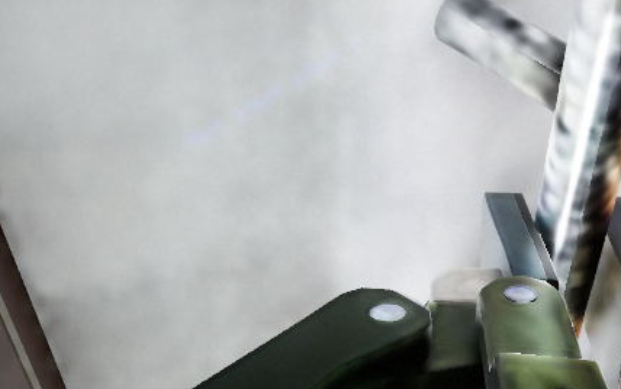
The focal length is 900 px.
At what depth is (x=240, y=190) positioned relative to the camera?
137mm

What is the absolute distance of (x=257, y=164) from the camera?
0.136 metres

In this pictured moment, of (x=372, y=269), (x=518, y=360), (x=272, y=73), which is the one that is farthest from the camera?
(x=372, y=269)

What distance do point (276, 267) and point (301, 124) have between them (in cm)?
2.8

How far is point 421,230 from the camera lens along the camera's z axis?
177 millimetres

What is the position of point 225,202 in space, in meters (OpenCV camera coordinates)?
(-0.013, 0.001, 0.136)

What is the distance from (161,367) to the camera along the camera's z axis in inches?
5.85

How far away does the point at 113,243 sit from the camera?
0.126m

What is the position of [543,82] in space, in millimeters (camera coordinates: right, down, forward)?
(34, -16, 130)

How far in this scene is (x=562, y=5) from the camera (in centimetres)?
16.5

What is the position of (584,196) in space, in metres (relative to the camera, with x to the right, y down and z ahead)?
(0.041, 0.000, 0.134)

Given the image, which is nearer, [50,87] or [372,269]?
[50,87]

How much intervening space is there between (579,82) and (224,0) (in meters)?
0.049

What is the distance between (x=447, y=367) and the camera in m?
0.115

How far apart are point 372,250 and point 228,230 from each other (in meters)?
0.039

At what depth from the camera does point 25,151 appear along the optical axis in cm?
10.9

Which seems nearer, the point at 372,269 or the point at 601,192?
the point at 601,192

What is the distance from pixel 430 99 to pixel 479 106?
1.6cm

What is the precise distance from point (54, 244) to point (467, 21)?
0.069 meters

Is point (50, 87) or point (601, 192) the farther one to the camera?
point (601, 192)

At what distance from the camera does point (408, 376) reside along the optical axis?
11.4cm

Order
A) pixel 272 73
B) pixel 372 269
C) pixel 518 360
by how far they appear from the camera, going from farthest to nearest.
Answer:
pixel 372 269 → pixel 272 73 → pixel 518 360

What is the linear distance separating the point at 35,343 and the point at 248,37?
5.7 cm
